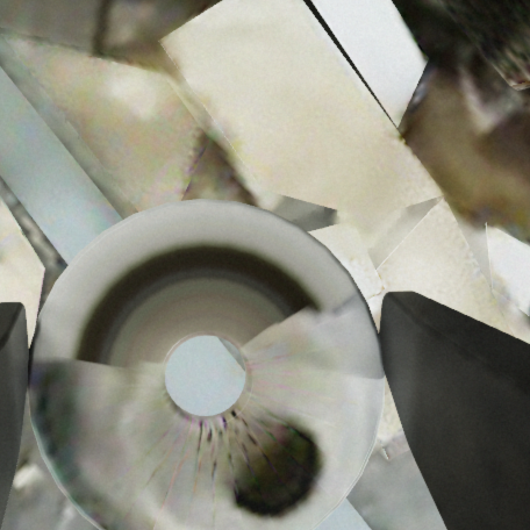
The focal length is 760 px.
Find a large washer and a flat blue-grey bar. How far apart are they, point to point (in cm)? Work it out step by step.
Large washer: pixel (270, 278), depth ≈ 11.0 cm
Flat blue-grey bar: pixel (40, 150), depth ≈ 20.2 cm
Gap in the image plane ≈ 5.2 cm
Depth gap = 20.2 − 11.0 = 9.2 cm
Total distance = √(gap in the image plane² + depth gap²) = √(5.2² + 9.2²) = 10.6 cm
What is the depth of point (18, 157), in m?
0.20
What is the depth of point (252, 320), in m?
0.11
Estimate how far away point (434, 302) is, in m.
0.10
